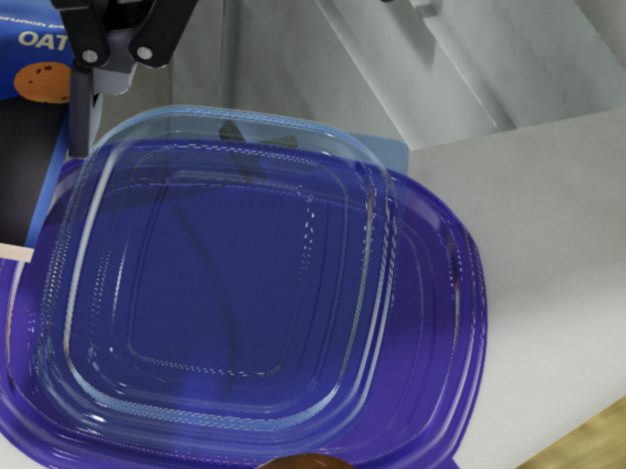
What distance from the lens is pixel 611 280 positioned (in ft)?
3.73

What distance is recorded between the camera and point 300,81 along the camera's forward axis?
1.67 m

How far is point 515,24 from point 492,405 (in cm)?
35.0

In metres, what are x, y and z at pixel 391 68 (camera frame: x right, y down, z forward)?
(0.038, -0.081, 1.554)

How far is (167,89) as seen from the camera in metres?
1.90

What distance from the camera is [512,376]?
3.600 feet

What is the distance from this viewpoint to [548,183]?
46.10 inches

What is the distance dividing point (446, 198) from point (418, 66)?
36.5 centimetres

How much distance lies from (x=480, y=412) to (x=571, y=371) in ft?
0.13

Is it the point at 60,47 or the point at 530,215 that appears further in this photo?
the point at 530,215

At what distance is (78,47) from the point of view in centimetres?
99.0

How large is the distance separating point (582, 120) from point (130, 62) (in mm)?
257

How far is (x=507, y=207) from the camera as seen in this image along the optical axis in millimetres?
1160

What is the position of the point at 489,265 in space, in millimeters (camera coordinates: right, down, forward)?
(62, 11, 1137)

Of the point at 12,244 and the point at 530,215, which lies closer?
the point at 12,244

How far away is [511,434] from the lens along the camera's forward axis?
1.08 metres
